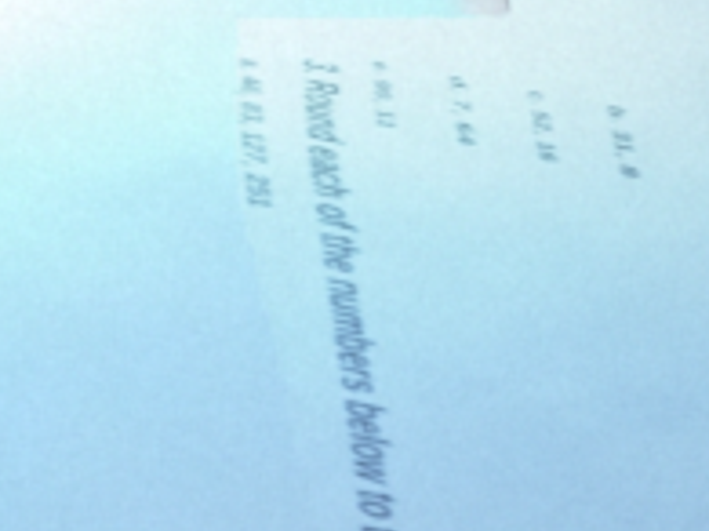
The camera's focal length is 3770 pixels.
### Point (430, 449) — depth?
15.9 in

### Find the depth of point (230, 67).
18.0 in

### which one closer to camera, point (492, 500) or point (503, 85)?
point (492, 500)

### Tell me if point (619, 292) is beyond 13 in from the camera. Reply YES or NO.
YES

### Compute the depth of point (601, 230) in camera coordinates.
17.2 in

